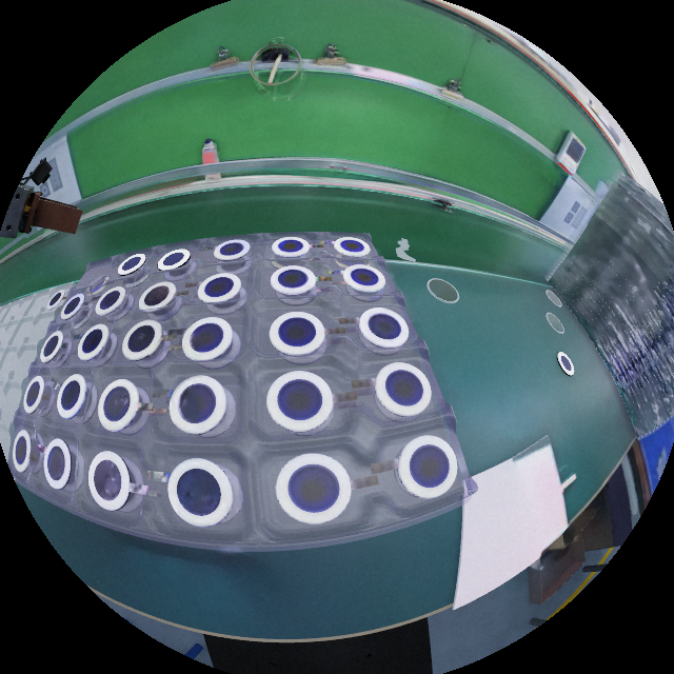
A straight line from the white-rimmed purple disc near (x=297, y=246) to the white paper sheet near (x=512, y=523) would be 345 mm long.
Measured from the camera, the farther of the clear plastic pocket tray near (x=251, y=477) and the spot at (x=422, y=270) is the spot at (x=422, y=270).
The distance between the lens and the white-rimmed purple disc near (x=297, y=246) is 254 mm.
For the white paper sheet near (x=512, y=523) versus the spot at (x=496, y=282), the deeper object is the spot at (x=496, y=282).
Looking through the camera, the bar near (x=359, y=70) is about 272 mm away.
Seen from the camera, of the spot at (x=409, y=484) and the spot at (x=404, y=336) the further one is the spot at (x=404, y=336).
The depth of the spot at (x=484, y=384) is 211 mm.
